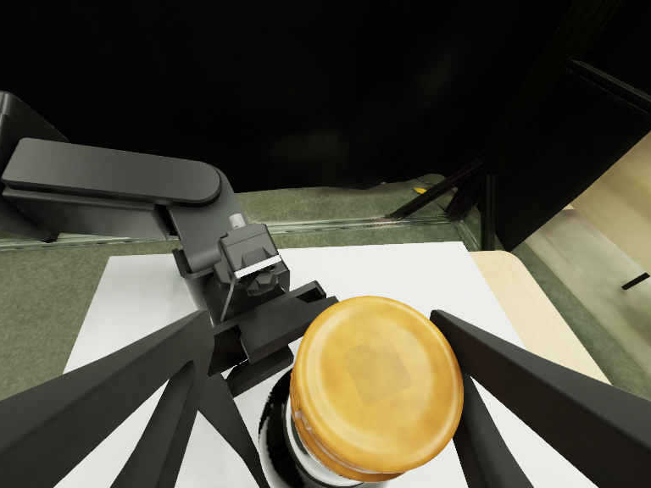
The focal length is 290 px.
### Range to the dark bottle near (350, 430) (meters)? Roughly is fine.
0.06

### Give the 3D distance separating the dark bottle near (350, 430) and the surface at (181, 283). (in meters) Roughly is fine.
0.33

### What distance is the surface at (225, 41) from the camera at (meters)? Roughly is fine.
0.88

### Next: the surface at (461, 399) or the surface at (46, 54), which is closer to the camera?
surface at (461, 399)

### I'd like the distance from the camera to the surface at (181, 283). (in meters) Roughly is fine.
0.34

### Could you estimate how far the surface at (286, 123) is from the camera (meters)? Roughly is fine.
1.17

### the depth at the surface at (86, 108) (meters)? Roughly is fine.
0.93

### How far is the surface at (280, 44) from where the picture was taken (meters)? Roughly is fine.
0.95

